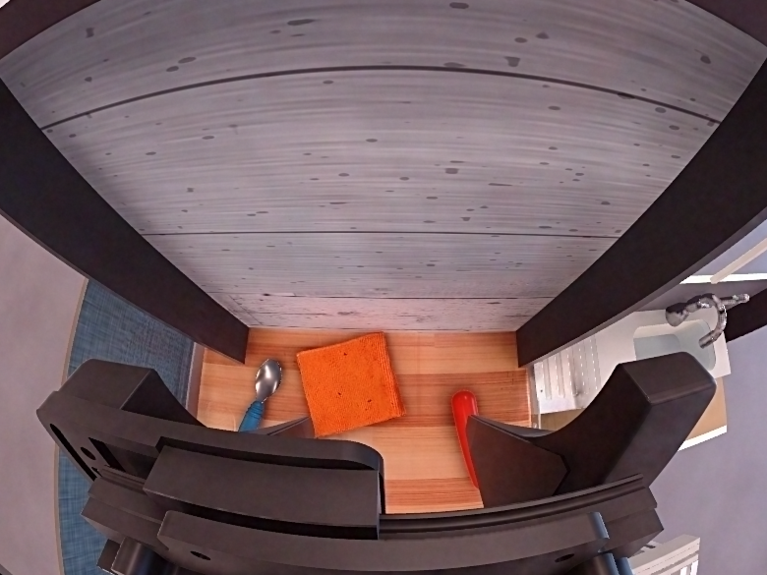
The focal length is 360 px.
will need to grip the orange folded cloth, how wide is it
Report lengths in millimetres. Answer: 100 mm
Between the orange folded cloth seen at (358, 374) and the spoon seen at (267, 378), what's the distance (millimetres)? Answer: 106 mm
